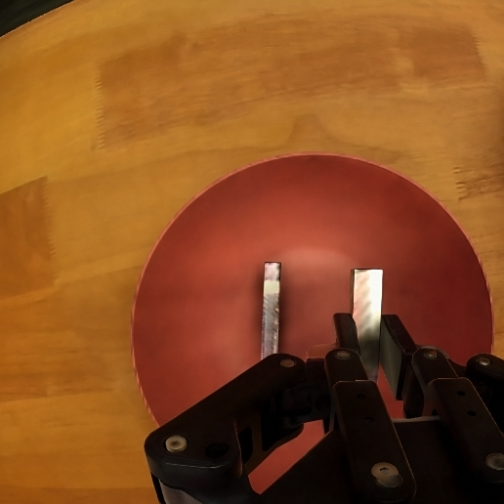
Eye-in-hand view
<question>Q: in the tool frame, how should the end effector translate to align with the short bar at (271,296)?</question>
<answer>Roughly 4.4 centimeters left and 0.1 centimeters up.</answer>
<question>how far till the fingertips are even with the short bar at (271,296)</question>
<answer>It's 4.6 centimeters.</answer>
